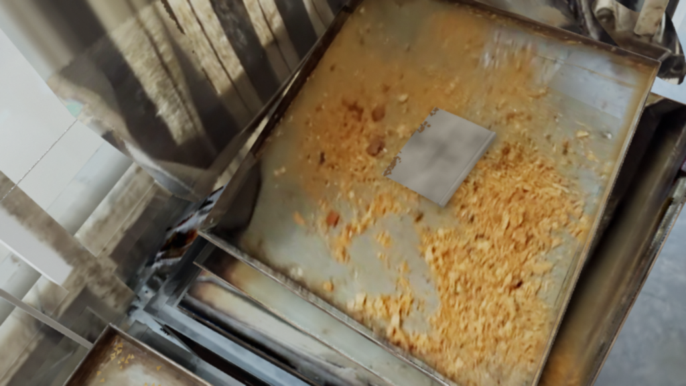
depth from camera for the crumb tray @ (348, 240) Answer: Approximately 76.6 cm
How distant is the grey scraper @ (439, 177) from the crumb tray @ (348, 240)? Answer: Approximately 13.0 cm
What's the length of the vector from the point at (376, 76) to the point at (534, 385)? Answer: Approximately 44.0 cm
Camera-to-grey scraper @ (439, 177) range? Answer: Approximately 77.6 cm
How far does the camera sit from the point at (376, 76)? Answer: Approximately 87.6 cm
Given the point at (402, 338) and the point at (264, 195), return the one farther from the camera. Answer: The point at (264, 195)
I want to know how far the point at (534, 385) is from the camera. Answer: Approximately 62.9 cm
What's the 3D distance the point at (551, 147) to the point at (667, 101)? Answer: Approximately 14.7 cm
